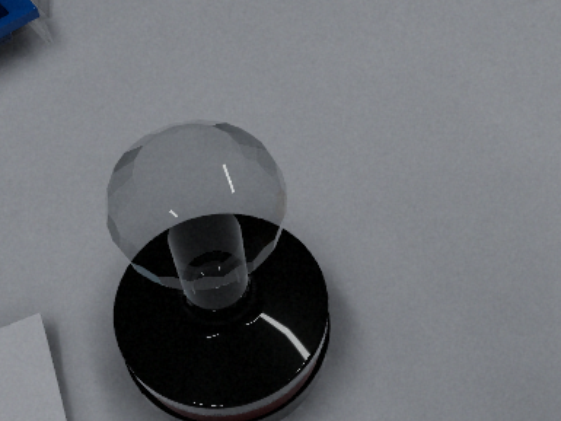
(1) I want to know how far the spot at pixel (286, 13) is from the clear handled stamp at (193, 319).
Solution: about 13.5 centimeters
(2) Give me the range from the camera to the clear handled stamp at (193, 319).
Solution: about 16.8 centimeters
(3) Now determine: the spot at pixel (249, 126) or the spot at pixel (198, 329), which is farther from the camera?
Solution: the spot at pixel (249, 126)
(4) How far is the spot at pixel (198, 329) located from the spot at pixel (93, 338)?
Solution: about 4.3 centimeters
(5) How far are the spot at pixel (347, 99) and the spot at pixel (249, 126) from each other?
Solution: about 3.3 centimeters
(6) Does the gap between the lens and the spot at pixel (347, 99) exceed 12 centimeters?
Solution: yes
